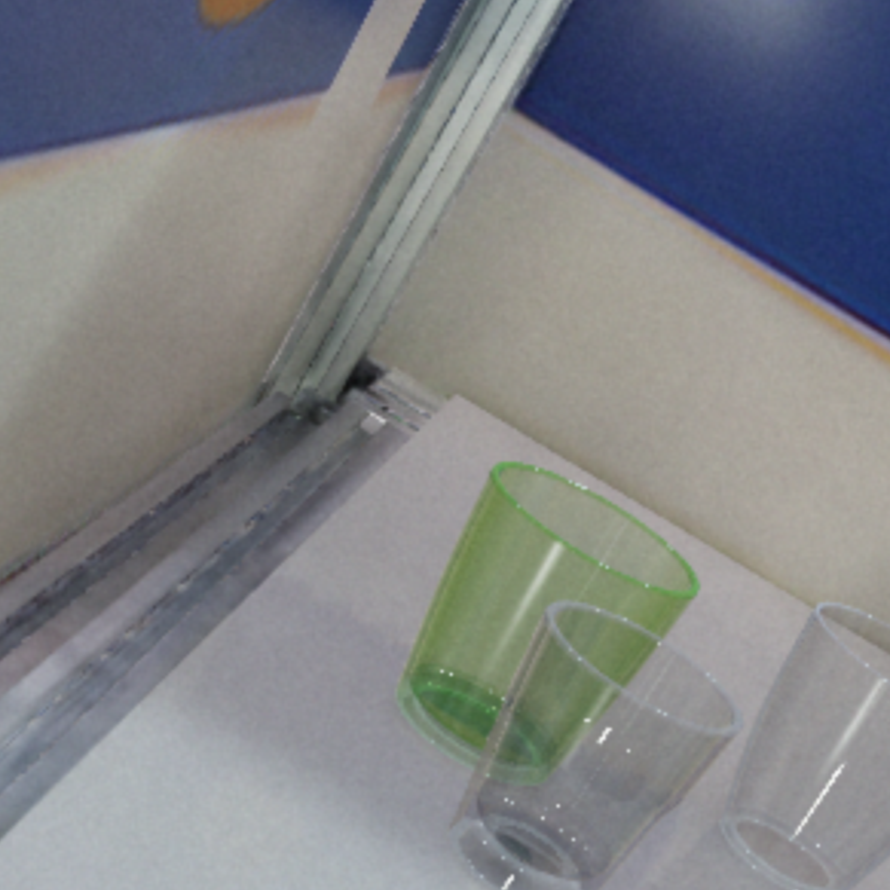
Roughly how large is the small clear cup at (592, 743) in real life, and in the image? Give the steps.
Physical size ≈ 8.9 cm
Endpoints: (496, 889), (663, 639)
Size in the image = √((663 − 496)² + (889 − 639)²) = 301 px
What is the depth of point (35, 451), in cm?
67.8
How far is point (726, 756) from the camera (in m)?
0.826
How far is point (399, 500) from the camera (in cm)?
88.7
